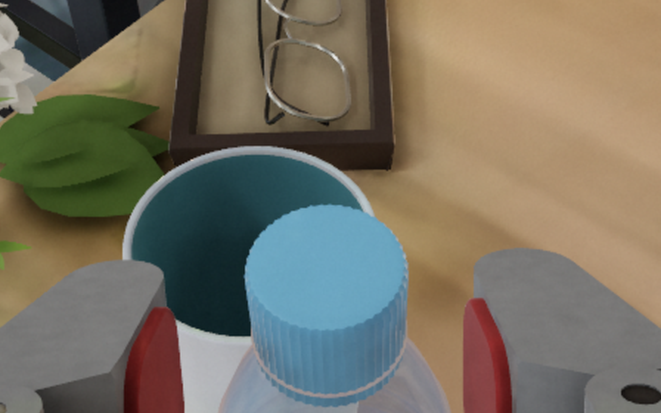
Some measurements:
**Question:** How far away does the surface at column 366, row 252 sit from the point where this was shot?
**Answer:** 213 mm

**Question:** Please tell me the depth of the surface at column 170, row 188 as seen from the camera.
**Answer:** 372 mm

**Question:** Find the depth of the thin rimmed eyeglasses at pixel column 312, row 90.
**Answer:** 524 mm

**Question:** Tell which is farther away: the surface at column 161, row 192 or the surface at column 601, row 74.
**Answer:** The surface at column 601, row 74

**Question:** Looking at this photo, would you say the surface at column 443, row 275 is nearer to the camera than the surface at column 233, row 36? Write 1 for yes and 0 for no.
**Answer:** 1

